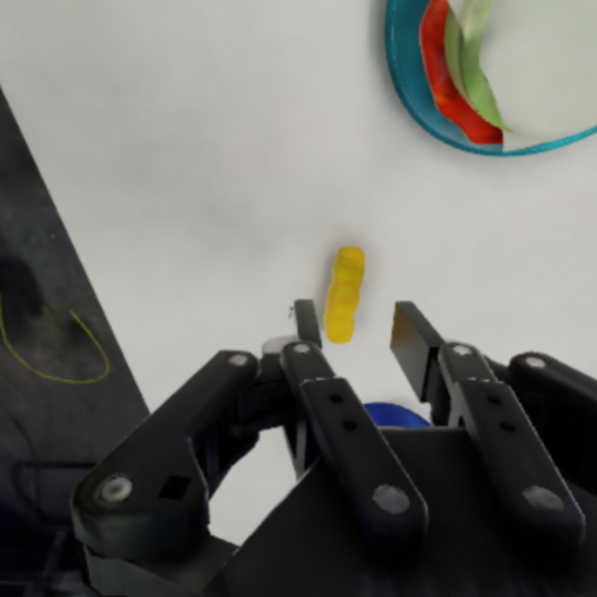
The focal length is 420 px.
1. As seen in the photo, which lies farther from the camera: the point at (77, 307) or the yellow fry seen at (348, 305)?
the point at (77, 307)
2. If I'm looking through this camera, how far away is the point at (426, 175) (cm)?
roughly 16.7cm
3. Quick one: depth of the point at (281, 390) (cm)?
roughly 12.1cm
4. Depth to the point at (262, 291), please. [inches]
roughly 8.1in
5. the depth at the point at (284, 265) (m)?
roughly 0.195m
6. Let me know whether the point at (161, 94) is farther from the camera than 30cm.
nope
